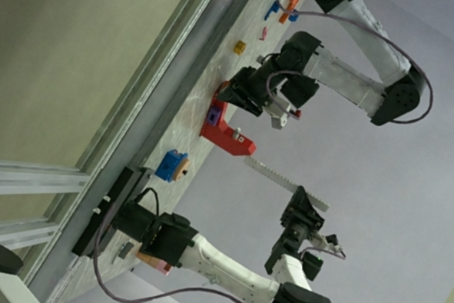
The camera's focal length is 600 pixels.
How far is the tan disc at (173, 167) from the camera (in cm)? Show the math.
Physical size ~ 7.4 cm
Endpoints: (166, 180), (182, 153)
Size in the image = sqrt((182 - 166)**2 + (180 - 153)**2) = 31 px
Depth = focal length * physical size / size in the image = 600 * 7.4 / 31 = 143.2 cm
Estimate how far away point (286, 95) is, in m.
1.334
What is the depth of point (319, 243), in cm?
155.4
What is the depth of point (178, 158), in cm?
134.7
